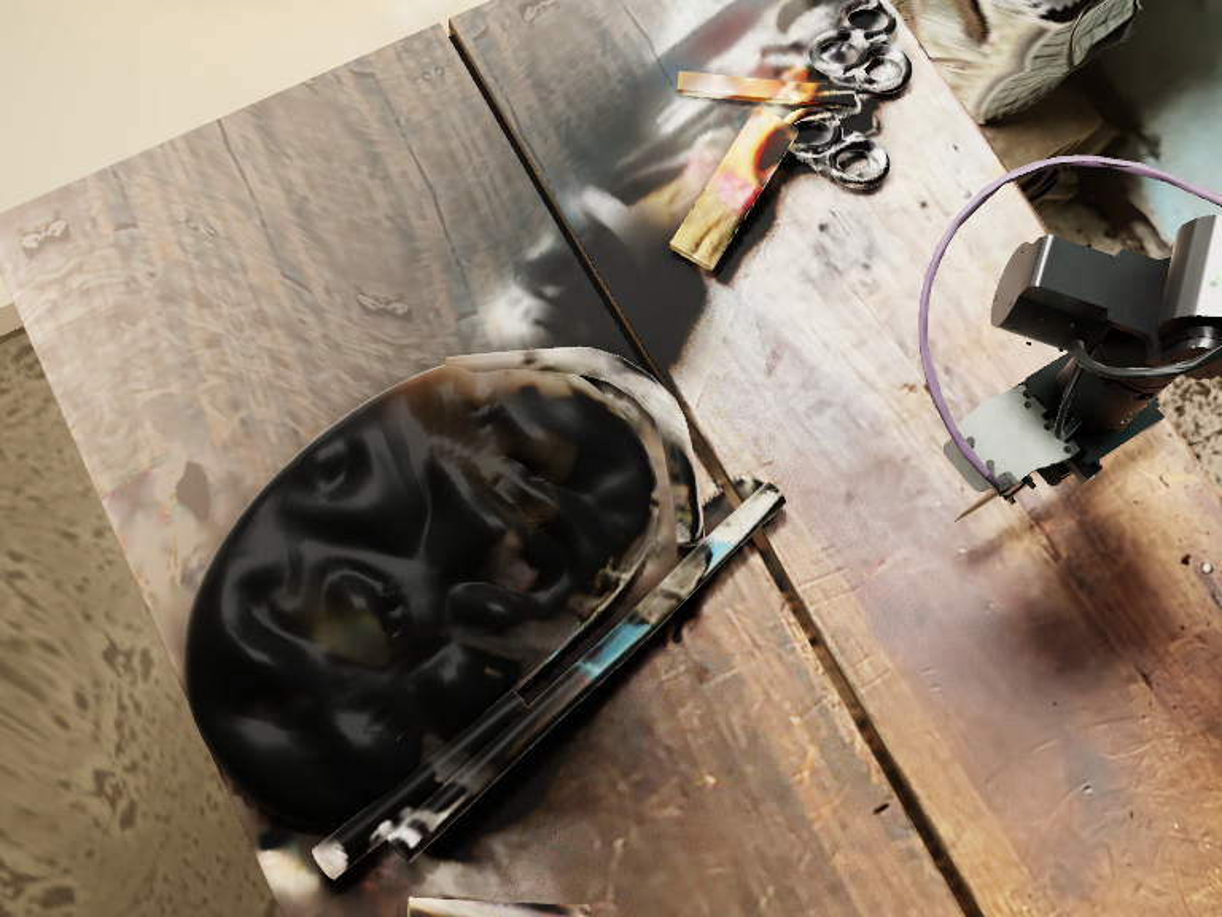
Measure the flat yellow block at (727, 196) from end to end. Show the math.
Actual size ≈ 14.3 cm
Endpoints: (689, 259), (778, 117)
Size in pixels = √((778 - 689)² + (259 - 117)²) = 168 px
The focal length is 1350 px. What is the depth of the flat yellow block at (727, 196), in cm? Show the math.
Distance = focal length × actual size / size in pixels = 1350 × 14.3 / 168 = 114.9 cm
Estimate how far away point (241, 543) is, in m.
0.994
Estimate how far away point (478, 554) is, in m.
0.982
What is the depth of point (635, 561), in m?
1.016
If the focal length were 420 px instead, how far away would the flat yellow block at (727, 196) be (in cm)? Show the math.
Distance = focal length × actual size / size in pixels = 420 × 14.3 / 168 = 35.8 cm
